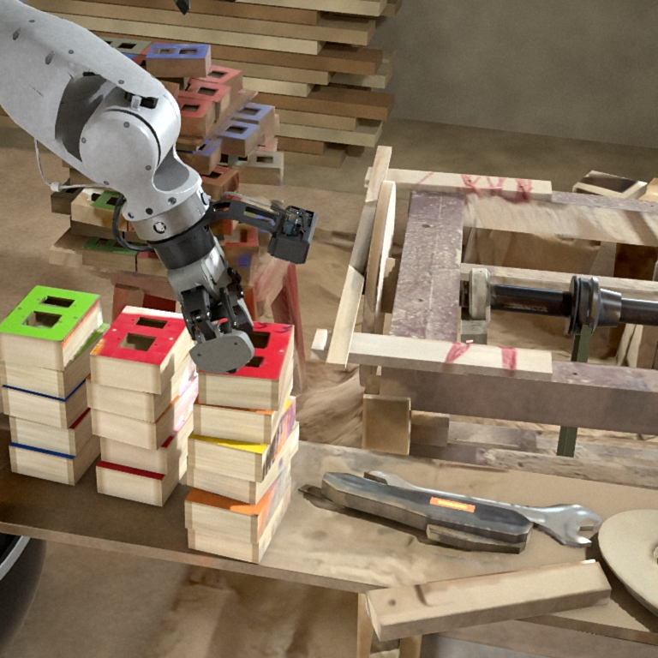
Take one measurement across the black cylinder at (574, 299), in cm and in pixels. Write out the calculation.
Actual span ≈ 8.5 cm
Opposite edges: (574, 275), (574, 333)
Apparent span = 333 − 275 = 58 px
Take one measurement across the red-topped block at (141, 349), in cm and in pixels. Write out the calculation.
Actual span ≈ 10.0 cm
Opposite edges: (98, 342), (184, 356)
Apparent span = √((184 − 98)² + (356 − 342)²) = 87 px
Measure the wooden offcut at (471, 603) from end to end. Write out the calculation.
Actual span ≈ 25.8 cm
Opposite edges: (369, 616), (610, 586)
Apparent span = √((610 − 369)² + (616 − 586)²) = 243 px
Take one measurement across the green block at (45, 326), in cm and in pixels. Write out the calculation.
Actual span ≈ 10.4 cm
Opposite edges: (2, 320), (93, 334)
Apparent span = √((93 − 2)² + (334 − 320)²) = 92 px
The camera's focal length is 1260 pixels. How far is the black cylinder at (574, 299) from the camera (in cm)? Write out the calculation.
Depth = focal length × actual span ÷ apparent span = 1260 × 8.5 ÷ 58 = 184.7 cm
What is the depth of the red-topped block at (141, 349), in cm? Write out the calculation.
Depth = focal length × actual span ÷ apparent span = 1260 × 10.0 ÷ 87 = 144.8 cm
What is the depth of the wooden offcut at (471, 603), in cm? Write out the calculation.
Depth = focal length × actual span ÷ apparent span = 1260 × 25.8 ÷ 243 = 133.8 cm
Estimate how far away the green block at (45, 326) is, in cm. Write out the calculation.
Depth = focal length × actual span ÷ apparent span = 1260 × 10.4 ÷ 92 = 142.4 cm
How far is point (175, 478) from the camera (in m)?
1.46
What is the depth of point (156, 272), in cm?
247.6
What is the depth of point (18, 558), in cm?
212.6
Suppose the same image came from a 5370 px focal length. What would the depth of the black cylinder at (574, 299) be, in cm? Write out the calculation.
Depth = focal length × actual span ÷ apparent span = 5370 × 8.5 ÷ 58 = 787.0 cm
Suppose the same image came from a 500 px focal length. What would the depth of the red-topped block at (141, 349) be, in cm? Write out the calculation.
Depth = focal length × actual span ÷ apparent span = 500 × 10.0 ÷ 87 = 57.5 cm
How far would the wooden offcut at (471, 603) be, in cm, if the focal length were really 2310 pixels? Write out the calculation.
Depth = focal length × actual span ÷ apparent span = 2310 × 25.8 ÷ 243 = 245.3 cm
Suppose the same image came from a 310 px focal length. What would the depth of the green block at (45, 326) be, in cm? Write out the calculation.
Depth = focal length × actual span ÷ apparent span = 310 × 10.4 ÷ 92 = 35.0 cm
